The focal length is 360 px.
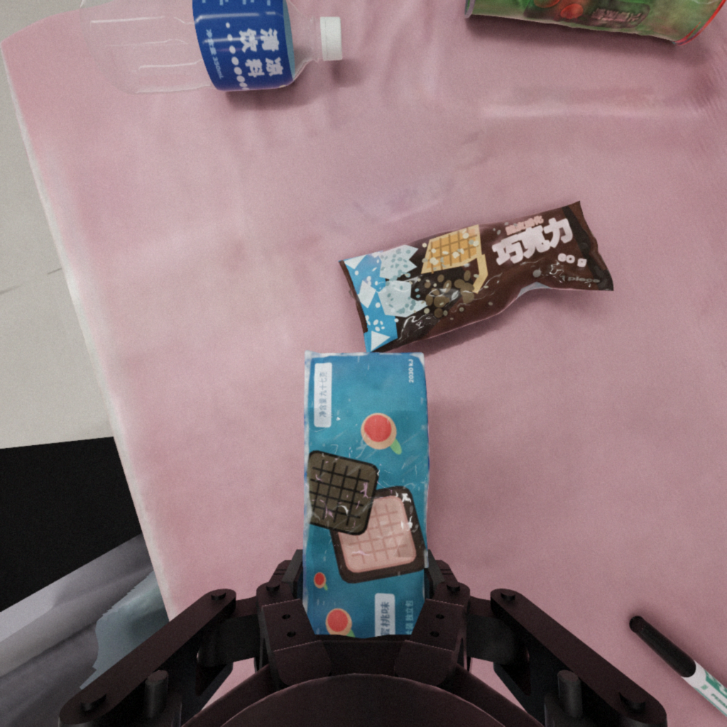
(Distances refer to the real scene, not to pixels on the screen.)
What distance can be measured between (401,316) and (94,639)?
1.611 feet

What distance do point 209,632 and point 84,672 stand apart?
427 millimetres

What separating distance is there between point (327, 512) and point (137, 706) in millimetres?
83

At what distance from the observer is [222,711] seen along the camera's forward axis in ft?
0.266

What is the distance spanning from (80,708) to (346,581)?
9.5 centimetres

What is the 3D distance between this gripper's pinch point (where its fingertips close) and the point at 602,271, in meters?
0.255

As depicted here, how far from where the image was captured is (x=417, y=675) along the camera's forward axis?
0.263 ft

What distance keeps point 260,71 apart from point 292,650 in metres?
0.380

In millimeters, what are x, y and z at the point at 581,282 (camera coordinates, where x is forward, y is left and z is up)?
(262, -159, 59)

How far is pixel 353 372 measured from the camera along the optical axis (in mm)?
164

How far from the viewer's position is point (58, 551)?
1.219 feet

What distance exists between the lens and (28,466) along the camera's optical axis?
0.372m

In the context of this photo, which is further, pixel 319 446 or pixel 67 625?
pixel 67 625

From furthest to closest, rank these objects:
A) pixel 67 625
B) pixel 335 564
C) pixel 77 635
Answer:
pixel 67 625, pixel 77 635, pixel 335 564

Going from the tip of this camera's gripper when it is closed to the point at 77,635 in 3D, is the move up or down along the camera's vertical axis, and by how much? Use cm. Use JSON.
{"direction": "down", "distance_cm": 19.7}

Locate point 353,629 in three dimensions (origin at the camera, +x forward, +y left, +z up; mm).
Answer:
(152, 4, -113)

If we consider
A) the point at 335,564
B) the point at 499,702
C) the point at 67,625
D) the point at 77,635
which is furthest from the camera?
the point at 67,625

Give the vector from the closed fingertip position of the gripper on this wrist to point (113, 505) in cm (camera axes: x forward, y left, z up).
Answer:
(29.3, 32.4, -8.3)

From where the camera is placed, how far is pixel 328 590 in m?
0.154

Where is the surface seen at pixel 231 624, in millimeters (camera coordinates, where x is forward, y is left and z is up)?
(124, 45, -90)

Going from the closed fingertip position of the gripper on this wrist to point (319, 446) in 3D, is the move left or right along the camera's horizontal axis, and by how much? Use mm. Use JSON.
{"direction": "left", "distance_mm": 20}

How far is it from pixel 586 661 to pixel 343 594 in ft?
0.301

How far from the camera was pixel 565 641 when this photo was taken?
10.4 cm

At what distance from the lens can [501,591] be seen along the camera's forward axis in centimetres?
12.9

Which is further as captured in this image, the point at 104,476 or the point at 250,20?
the point at 104,476

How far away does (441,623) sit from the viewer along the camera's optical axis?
0.341 ft

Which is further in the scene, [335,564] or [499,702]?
[335,564]
